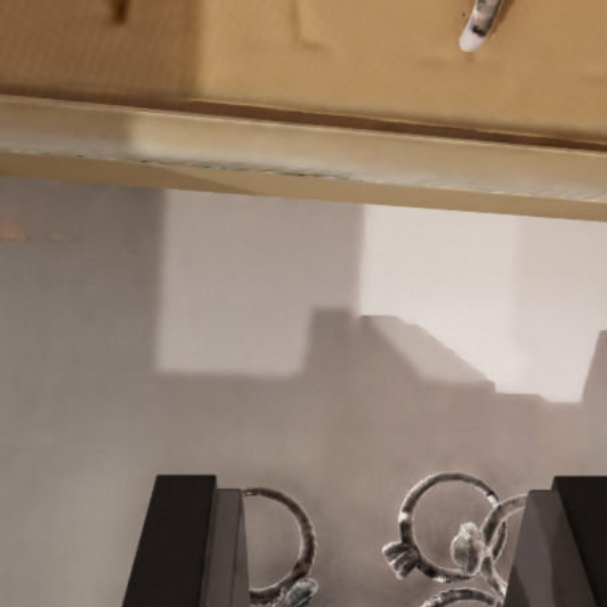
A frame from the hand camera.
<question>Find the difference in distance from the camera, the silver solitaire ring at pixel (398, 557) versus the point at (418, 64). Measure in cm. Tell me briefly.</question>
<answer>4.2cm more distance.</answer>
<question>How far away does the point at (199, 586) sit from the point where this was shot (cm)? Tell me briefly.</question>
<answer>Close to 7.8cm.</answer>
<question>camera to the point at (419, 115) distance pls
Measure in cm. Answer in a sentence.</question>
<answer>It's about 9.9cm away.</answer>
